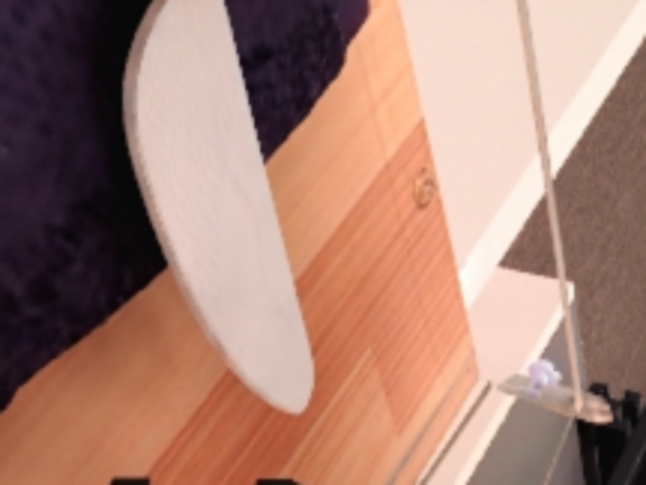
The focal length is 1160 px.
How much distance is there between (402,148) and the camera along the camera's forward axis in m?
0.23

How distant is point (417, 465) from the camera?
261 millimetres

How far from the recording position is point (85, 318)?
137 millimetres

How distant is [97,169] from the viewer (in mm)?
135

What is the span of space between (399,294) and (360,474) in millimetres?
37

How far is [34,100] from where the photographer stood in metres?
0.12

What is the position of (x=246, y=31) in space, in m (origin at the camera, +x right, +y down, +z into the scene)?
(-0.010, -0.029, 0.157)

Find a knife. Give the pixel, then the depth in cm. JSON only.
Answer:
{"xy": [258, 339], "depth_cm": 16.1}

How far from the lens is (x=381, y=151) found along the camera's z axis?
222 millimetres

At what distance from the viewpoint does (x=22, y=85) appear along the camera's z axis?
12.3cm

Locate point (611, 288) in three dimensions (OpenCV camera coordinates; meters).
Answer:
(0.487, 0.079, 2.065)

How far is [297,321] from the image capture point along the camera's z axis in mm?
173
